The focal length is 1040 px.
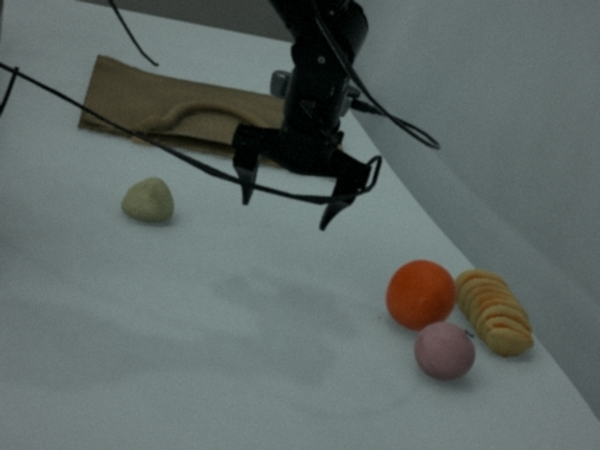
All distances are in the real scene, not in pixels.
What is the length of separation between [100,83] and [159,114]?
122 millimetres

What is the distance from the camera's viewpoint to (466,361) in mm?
1032

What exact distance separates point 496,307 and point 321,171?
0.26 m

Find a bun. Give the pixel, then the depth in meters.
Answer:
(142,200), 1.196 meters

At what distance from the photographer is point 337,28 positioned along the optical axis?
0.93 meters

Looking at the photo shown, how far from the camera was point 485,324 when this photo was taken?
1.14 m

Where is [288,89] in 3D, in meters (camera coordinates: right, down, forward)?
(-0.011, -0.130, 0.996)

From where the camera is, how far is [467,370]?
1.04m

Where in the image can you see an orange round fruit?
(434, 295)

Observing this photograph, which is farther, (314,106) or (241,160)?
(241,160)

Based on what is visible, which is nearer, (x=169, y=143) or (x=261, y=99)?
(x=169, y=143)

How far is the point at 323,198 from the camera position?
1023 mm

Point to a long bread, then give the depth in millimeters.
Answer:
[496, 311], 1140 millimeters

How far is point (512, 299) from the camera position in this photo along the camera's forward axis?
1.16m

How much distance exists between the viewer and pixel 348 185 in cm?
106.5

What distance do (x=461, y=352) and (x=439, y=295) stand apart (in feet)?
0.29

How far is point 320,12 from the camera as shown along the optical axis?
0.92 metres

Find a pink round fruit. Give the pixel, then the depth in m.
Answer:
[438,341], 1.030 m

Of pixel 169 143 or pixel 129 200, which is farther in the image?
pixel 169 143

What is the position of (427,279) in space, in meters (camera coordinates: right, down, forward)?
(0.135, 0.058, 1.101)

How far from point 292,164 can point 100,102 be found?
20.83 inches
